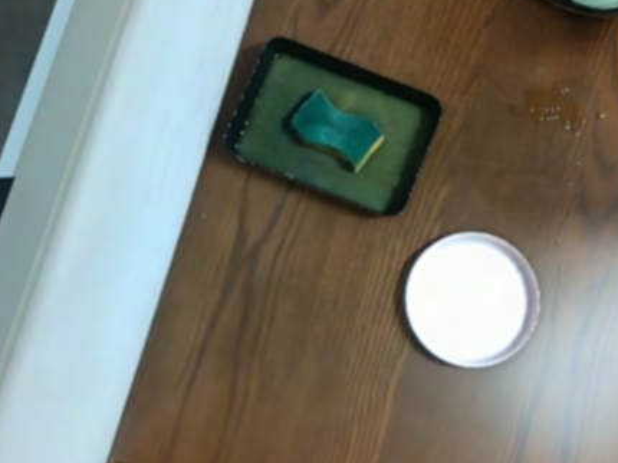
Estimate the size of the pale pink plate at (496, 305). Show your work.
Real size ≈ 18.6 cm
Edge pixels: (472, 232), (472, 366)
Size in pixels = 366 − 232 = 134 px
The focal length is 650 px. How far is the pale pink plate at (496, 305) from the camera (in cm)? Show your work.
Distance from the camera = focal length × real size ÷ size in pixels = 650 × 18.6 ÷ 134 = 90.2 cm
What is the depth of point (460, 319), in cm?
91.9
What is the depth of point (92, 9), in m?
0.569
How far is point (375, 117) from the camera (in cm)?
94.6
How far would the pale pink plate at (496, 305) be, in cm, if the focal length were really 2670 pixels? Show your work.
Distance from the camera = focal length × real size ÷ size in pixels = 2670 × 18.6 ÷ 134 = 370.6 cm
